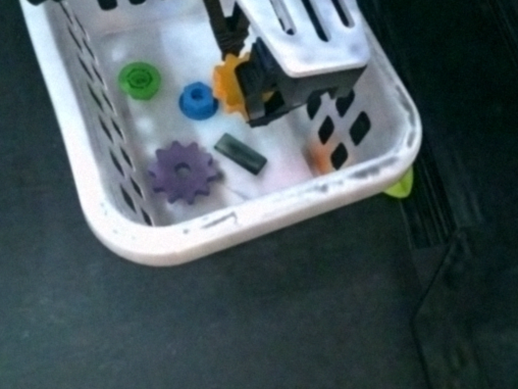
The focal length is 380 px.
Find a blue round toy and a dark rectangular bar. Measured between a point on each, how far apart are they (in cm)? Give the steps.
Blue round toy: at (188, 96), depth ≈ 32.0 cm
Dark rectangular bar: at (234, 152), depth ≈ 31.8 cm
Offset across the image ≈ 6.2 cm
Depth offset = 32.0 - 31.8 = 0.2 cm
Total distance = √(offset across the image² + depth offset²) = √(6.2² + 0.2²) = 6.2 cm
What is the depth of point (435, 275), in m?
0.282
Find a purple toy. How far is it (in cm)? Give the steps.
Position in the image: (193, 157)
Edge pixels: (147, 171), (217, 174)
Size in the image = √((217 - 147)² + (174 - 171)²) = 70 px
Physical size ≈ 5.4 cm
Depth = focal length · physical size / size in the image = 380 · 5.4 / 70 = 29.3 cm
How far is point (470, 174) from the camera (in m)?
0.364
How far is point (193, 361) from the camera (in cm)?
27.7
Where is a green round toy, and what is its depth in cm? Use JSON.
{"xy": [134, 70], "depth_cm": 32.3}
